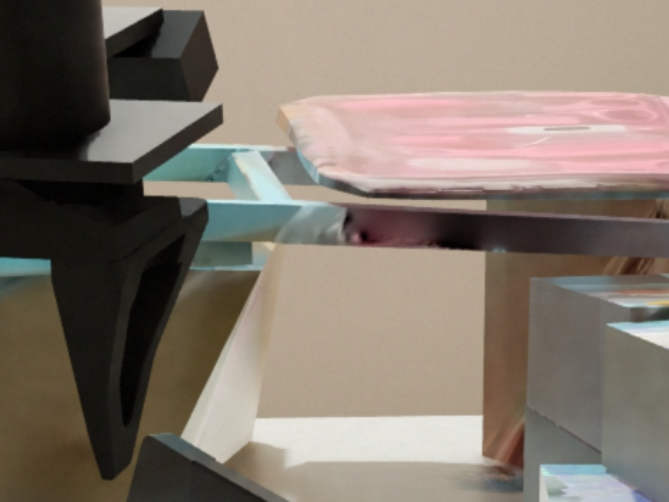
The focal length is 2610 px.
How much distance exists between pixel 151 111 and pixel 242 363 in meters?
0.397

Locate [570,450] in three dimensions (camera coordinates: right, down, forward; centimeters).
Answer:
(9.2, 7.8, 101.5)

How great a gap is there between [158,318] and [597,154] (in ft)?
1.147

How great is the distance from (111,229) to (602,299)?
33.4 cm

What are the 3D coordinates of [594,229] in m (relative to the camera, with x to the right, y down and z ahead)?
(0.100, -0.008, 1.004)

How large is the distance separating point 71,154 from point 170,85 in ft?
0.349

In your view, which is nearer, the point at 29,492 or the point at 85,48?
the point at 85,48

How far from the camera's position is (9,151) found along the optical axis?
2.268 ft

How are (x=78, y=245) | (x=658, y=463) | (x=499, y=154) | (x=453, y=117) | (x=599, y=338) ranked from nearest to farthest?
(x=78, y=245) → (x=658, y=463) → (x=599, y=338) → (x=499, y=154) → (x=453, y=117)

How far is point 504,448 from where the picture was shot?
1258 mm

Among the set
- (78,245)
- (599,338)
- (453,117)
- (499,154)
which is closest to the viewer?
(78,245)

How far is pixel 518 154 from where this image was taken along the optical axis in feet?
3.468

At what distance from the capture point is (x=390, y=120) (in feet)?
3.735

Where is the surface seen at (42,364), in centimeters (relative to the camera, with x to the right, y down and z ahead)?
(-11.6, 4.5, 104.0)

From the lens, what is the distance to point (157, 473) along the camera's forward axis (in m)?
0.898

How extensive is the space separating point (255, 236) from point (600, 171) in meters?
0.135

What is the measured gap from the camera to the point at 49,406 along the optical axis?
3.431 feet

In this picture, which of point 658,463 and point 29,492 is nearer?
point 658,463

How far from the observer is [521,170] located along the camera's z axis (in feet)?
3.320

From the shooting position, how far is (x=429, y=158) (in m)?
1.041

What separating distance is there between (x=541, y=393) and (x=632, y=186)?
0.378ft

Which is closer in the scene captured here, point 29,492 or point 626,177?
point 626,177

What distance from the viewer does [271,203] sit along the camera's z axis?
0.999m
